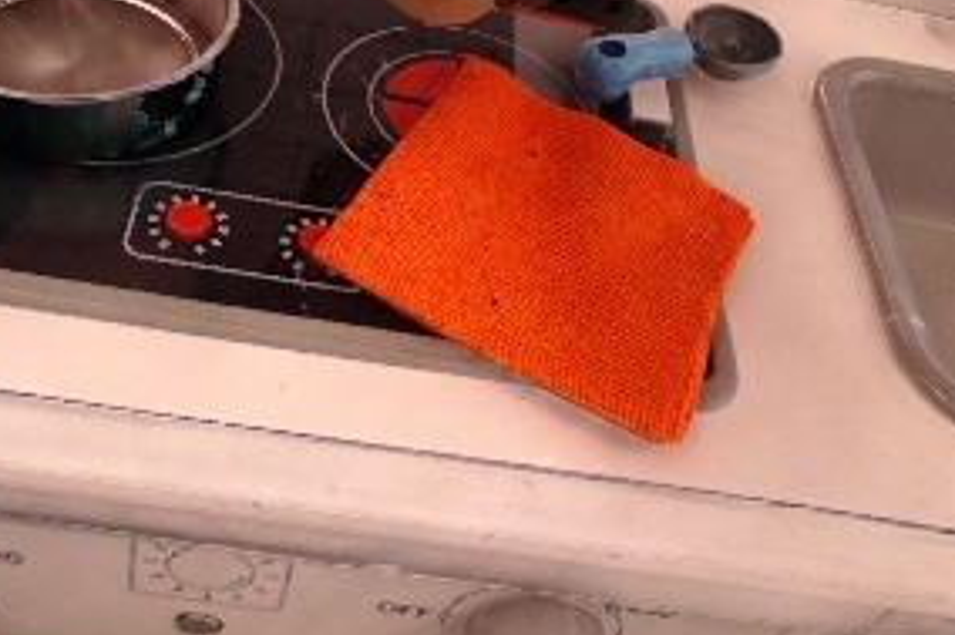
the orange square cloth width = 0.11 metres.
